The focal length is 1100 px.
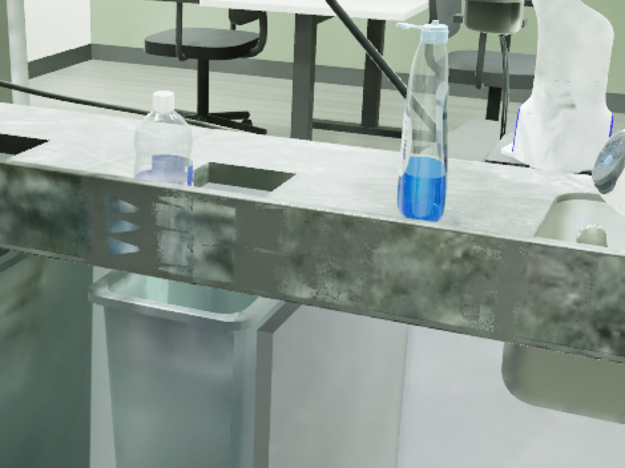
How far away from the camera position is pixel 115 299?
138.0cm

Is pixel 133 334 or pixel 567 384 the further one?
pixel 133 334

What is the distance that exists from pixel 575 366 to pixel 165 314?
0.496m

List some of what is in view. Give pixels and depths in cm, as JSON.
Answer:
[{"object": "clear bottle", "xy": [418, 201], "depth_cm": 133.5}]

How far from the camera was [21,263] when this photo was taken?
5.197 ft

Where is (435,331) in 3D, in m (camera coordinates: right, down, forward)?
(0.188, 0.151, 1.709)

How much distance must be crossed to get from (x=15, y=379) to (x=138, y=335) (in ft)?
1.067

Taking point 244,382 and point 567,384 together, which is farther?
point 244,382

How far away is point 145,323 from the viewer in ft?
4.571

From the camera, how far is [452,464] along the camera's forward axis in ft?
5.798

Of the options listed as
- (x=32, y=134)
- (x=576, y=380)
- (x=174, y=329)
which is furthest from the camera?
(x=32, y=134)

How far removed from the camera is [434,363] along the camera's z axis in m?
1.725

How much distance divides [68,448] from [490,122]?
1.132 m

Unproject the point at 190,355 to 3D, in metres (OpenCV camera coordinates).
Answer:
(-0.155, 0.155, 1.385)

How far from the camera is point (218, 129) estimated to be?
1762 millimetres

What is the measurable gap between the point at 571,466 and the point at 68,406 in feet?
2.646

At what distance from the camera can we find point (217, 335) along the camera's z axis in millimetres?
1361

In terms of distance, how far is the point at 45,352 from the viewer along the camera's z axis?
169.5 cm
